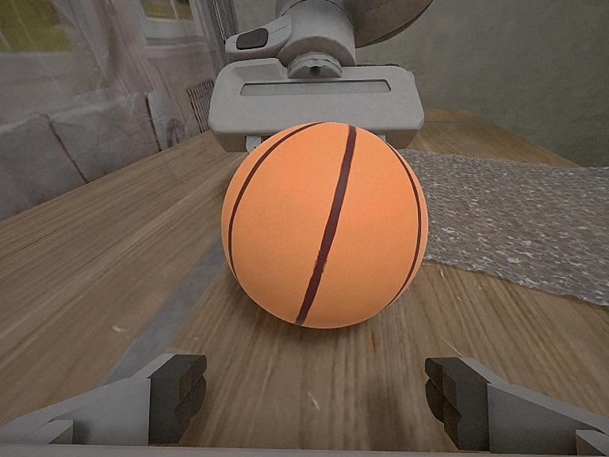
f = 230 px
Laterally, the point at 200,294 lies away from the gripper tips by 8.4cm to the left.
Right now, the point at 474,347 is 11.5cm from the gripper tips.
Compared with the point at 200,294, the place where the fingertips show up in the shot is lower.
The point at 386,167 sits 8.4cm from the gripper's fingertips.
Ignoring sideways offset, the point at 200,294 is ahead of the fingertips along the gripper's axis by 8.7cm.
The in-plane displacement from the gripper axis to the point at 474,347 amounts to 9.7cm to the right and 1.6cm down.
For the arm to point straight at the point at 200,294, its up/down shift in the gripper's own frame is 0.8cm up.
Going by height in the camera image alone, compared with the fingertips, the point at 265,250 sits higher.
